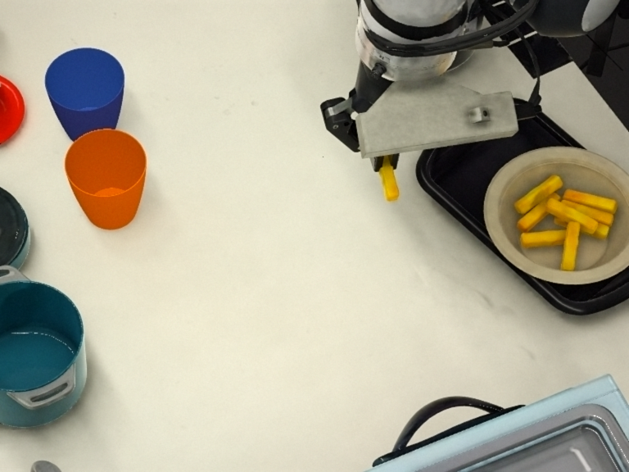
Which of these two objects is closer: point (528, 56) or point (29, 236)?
point (29, 236)

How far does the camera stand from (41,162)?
1.932 m

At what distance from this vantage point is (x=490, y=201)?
1868 millimetres

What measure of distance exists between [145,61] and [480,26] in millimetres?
346

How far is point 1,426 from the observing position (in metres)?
1.773

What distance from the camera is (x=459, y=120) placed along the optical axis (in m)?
1.619

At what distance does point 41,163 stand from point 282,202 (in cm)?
24.4

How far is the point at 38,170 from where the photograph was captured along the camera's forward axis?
6.321ft

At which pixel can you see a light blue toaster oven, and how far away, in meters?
(430,447), 1.543 meters

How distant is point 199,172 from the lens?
6.331ft

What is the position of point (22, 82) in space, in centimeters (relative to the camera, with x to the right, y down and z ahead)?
(-29.9, -15.7, 198.5)

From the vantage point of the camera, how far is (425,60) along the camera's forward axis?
160.8cm

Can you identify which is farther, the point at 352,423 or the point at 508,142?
the point at 508,142

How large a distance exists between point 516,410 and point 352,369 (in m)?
0.280

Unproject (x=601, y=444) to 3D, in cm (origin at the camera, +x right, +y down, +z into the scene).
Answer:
(23.0, 16.7, 155.6)

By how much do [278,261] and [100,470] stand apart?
0.274 m

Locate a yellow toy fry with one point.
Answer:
(386, 174)

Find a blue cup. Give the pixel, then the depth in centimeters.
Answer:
(92, 91), 195.3 centimeters

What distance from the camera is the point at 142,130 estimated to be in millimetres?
1956

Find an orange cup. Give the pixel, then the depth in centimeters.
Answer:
(115, 161), 189.0 centimeters
